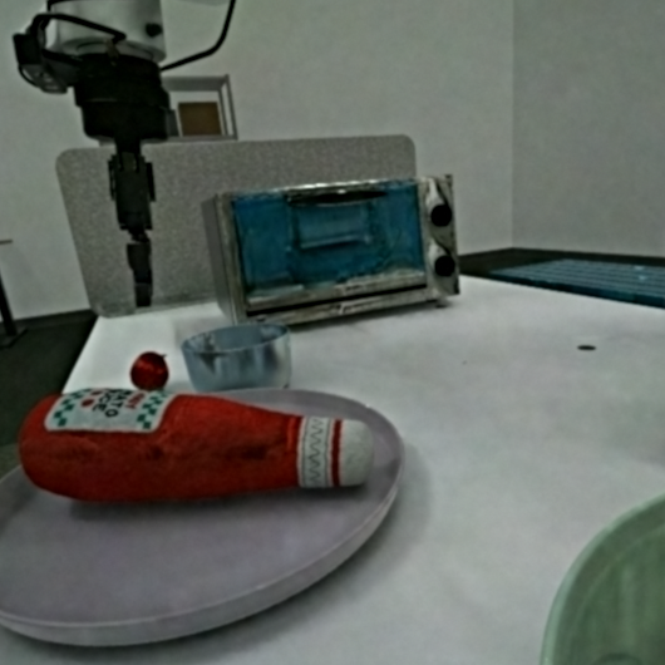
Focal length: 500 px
Input: farther from camera: pixel column 19, row 535 or the red round fruit seen at column 152, row 365?
Output: the red round fruit seen at column 152, row 365
Input: farther from camera: pixel column 183, row 208 or the red ketchup bottle seen at column 132, row 446?
Output: pixel column 183, row 208
Input: farther from camera: pixel column 269, row 279 or pixel column 636, row 654?
Output: pixel column 269, row 279
